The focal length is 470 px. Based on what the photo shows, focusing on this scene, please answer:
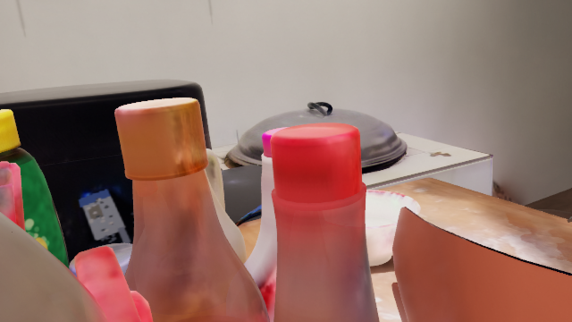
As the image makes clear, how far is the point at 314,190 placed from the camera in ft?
0.441

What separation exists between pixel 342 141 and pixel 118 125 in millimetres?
90

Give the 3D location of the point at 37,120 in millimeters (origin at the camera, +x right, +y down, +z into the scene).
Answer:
(-260, -42, 492)

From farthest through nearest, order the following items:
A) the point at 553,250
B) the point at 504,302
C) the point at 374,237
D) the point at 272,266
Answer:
the point at 553,250, the point at 374,237, the point at 272,266, the point at 504,302

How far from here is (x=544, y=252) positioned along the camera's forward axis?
51.2 cm

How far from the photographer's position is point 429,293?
128 millimetres

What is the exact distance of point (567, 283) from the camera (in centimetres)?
8.4

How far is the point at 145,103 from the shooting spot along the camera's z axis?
0.611 feet

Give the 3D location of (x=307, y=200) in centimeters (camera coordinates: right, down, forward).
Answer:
(0.6, 1.1, 13.5)

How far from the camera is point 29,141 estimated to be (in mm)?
492

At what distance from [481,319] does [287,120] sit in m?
1.323

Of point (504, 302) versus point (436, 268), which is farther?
point (436, 268)

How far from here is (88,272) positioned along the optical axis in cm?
10.9

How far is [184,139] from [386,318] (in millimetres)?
313

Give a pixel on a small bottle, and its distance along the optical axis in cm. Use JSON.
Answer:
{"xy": [310, 261], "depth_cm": 13.9}

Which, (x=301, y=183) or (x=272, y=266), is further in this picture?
(x=272, y=266)

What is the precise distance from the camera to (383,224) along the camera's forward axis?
1.802 feet
